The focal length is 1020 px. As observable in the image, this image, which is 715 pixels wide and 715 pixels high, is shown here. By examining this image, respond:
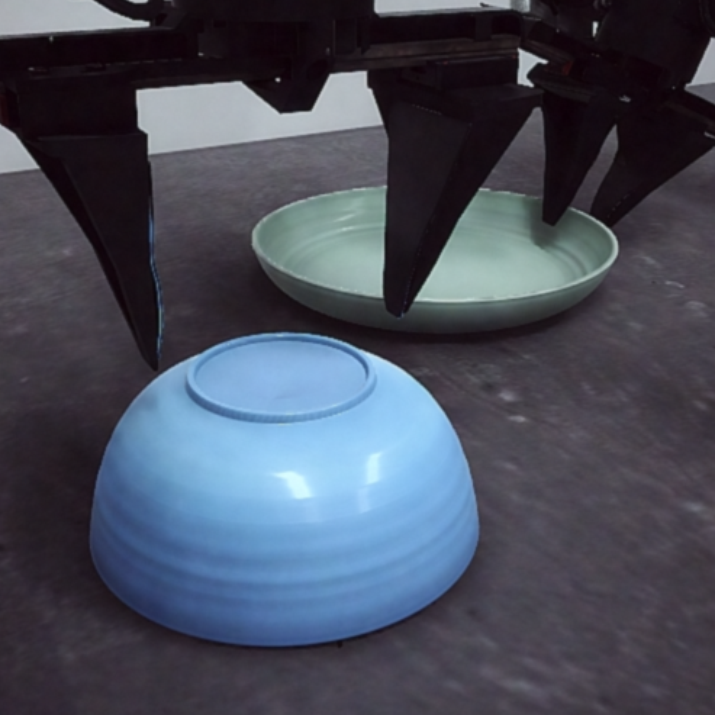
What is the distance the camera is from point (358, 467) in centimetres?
30.2

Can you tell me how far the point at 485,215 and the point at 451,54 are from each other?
32.8 centimetres

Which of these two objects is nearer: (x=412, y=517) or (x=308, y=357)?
(x=412, y=517)

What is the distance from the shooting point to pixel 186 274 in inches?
22.98

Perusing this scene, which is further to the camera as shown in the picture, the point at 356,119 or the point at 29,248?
the point at 356,119

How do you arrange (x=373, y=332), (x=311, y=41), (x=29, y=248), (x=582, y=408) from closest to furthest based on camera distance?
(x=311, y=41), (x=582, y=408), (x=373, y=332), (x=29, y=248)

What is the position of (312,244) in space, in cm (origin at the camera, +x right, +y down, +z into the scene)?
(-2.7, -6.8, 61.1)

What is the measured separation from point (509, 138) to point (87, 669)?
0.199m

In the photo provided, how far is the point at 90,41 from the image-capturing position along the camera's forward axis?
0.264 metres

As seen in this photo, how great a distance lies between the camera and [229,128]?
0.880 meters

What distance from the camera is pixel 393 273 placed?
0.341 meters

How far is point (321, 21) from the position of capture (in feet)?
0.865

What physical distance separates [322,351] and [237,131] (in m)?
0.576

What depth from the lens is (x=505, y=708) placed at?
0.279 meters

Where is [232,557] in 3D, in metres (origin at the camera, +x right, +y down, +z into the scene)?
(-0.036, 0.057, 0.292)

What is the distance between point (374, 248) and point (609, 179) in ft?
0.471

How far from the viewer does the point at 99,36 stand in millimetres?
260
